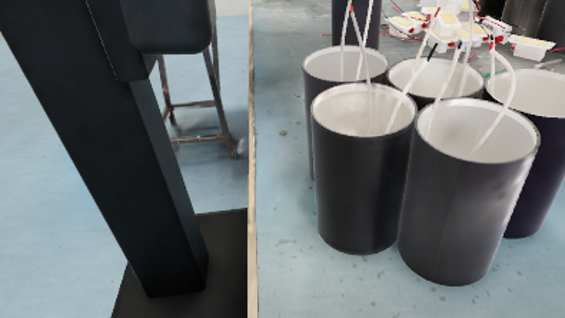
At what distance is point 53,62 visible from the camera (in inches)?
28.85

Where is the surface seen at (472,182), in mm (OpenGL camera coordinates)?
(157, -20, -304)

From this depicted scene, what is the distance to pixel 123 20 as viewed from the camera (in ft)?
2.216

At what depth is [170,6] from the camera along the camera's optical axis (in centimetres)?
66.5

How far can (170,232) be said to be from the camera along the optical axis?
102.8 centimetres

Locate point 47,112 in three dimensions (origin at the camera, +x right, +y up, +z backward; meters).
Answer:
(-0.462, 0.091, -0.795)

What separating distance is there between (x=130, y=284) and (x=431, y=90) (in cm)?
113.1

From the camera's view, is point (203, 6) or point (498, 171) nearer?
point (498, 171)

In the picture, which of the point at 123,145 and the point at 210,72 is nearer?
the point at 123,145

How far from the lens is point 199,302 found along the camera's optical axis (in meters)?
1.168

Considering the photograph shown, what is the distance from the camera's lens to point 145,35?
2.269 ft

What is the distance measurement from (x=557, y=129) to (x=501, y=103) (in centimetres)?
5.3

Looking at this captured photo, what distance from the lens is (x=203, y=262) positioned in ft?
3.995

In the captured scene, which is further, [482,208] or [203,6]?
[203,6]

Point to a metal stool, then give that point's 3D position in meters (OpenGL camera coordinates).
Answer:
[218, 106], at (-0.313, 0.257, -1.923)

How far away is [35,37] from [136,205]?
1.382ft

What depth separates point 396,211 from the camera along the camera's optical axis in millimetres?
408

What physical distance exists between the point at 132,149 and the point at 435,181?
2.317 feet
